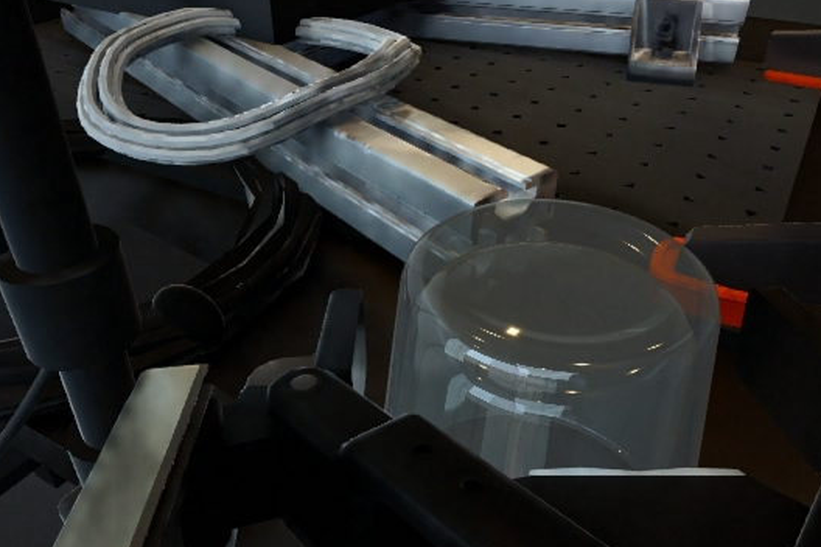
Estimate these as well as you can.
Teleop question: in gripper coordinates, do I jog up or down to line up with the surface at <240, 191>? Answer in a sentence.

In the gripper's own frame, the vertical direction toward the surface at <240, 191> is down.

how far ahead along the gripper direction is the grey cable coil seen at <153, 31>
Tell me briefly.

Estimated 20.2 centimetres.

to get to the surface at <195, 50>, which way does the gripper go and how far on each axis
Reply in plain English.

13.9 centimetres to the left, 3.6 centimetres up and 20.7 centimetres forward, relative to the hand.

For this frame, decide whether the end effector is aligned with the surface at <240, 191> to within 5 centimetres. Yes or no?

No

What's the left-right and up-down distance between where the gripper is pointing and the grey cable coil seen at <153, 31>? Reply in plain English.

Needs 15.7 centimetres to the left and 4.5 centimetres up to point at the grey cable coil seen at <153, 31>.

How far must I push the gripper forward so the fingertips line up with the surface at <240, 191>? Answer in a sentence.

The surface at <240, 191> is 15.5 centimetres ahead.

